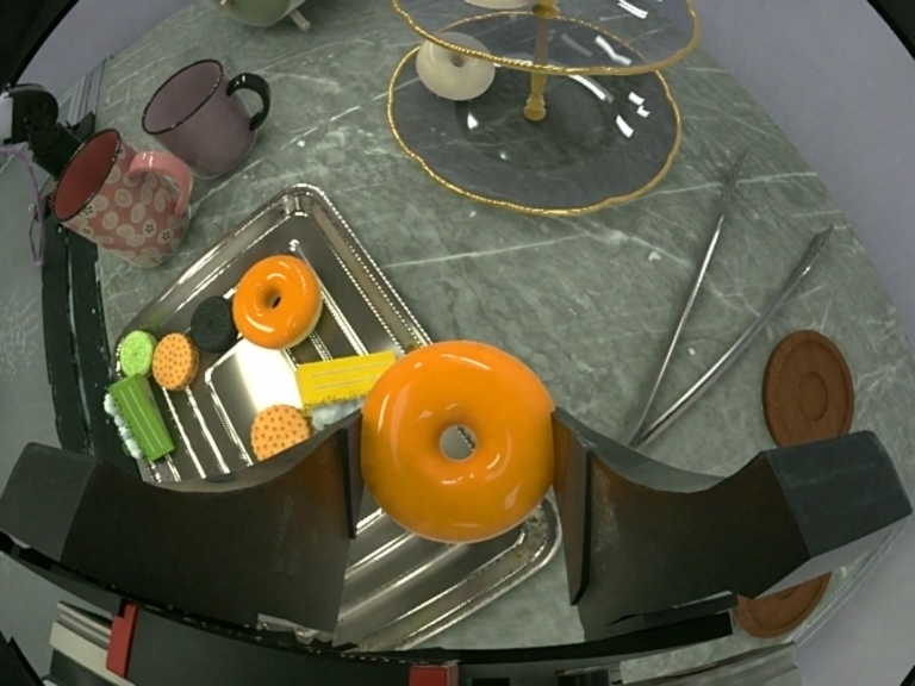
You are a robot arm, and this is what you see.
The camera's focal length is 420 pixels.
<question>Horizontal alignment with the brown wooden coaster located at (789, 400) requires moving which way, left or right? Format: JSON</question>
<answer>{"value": "right"}</answer>
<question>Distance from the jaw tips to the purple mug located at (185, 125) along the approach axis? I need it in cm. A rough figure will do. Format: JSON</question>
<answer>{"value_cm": 22}</answer>
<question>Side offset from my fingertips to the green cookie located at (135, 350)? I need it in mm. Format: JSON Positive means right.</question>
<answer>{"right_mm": -275}</answer>
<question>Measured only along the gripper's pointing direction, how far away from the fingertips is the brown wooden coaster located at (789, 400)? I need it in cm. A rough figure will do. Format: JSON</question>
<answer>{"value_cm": 6}</answer>
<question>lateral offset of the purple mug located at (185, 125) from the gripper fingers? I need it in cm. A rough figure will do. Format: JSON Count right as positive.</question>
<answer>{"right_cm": -22}</answer>
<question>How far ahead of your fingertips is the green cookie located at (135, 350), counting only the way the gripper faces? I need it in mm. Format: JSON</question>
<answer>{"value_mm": 106}</answer>
